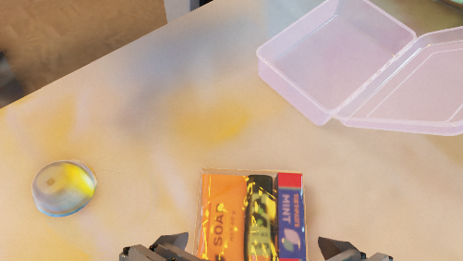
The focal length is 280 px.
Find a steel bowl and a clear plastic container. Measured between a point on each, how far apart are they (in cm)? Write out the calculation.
Steel bowl: at (49, 185), depth ≈ 23.9 cm
Clear plastic container: at (346, 78), depth ≈ 32.6 cm
Offset in the image plane ≈ 31.5 cm
Depth offset = 32.6 - 23.9 = 8.7 cm
Distance = √(offset in the image plane² + depth offset²) = √(31.5² + 8.7²) = 32.7 cm
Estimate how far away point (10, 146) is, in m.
0.27
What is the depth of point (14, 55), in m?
1.16
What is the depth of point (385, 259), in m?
0.14
